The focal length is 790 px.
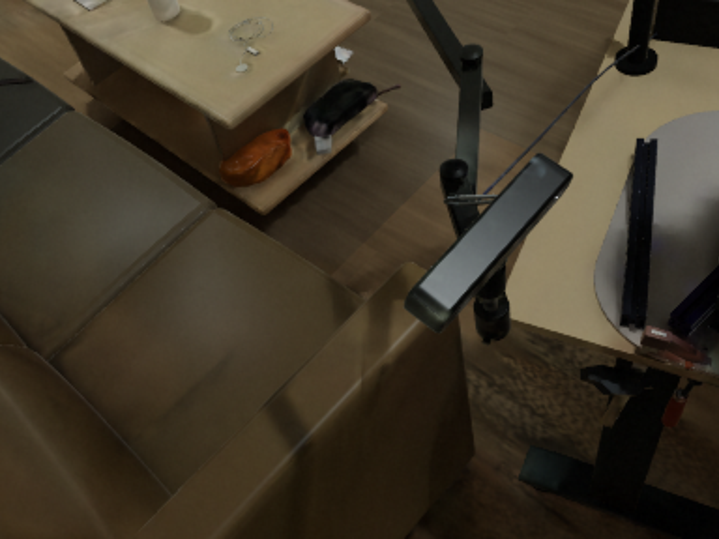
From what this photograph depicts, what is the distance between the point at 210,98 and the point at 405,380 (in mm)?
1029

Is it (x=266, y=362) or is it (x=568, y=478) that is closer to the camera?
(x=266, y=362)

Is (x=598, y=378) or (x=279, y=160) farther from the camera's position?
(x=279, y=160)

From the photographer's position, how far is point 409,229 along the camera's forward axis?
2.16 meters

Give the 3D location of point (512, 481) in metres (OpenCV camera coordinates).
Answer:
(0.323, 0.451, 1.698)

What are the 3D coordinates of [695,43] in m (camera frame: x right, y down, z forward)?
(0.547, -0.368, 1.320)

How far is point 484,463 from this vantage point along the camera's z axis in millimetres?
1733

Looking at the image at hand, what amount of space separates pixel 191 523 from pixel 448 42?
2.245 ft

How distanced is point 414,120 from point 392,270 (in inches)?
22.25

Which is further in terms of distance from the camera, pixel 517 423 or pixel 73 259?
pixel 517 423

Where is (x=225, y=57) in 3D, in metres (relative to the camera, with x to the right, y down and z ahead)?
(-0.343, -0.544, 2.007)

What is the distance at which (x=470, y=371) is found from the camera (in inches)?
73.66

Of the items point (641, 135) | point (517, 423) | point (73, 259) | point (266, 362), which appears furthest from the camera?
point (517, 423)

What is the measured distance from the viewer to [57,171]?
1.84m

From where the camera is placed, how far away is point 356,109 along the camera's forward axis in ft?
7.31

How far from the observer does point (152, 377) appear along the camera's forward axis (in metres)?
1.46

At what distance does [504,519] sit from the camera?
1.65 m

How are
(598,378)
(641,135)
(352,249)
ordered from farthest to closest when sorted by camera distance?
(352,249), (641,135), (598,378)

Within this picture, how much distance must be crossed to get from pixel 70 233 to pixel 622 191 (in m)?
1.16

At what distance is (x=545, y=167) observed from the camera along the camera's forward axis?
609 mm

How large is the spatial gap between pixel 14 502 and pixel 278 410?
0.36 metres

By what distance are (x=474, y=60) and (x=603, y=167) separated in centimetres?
44.5

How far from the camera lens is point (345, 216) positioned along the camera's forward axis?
222.6 centimetres
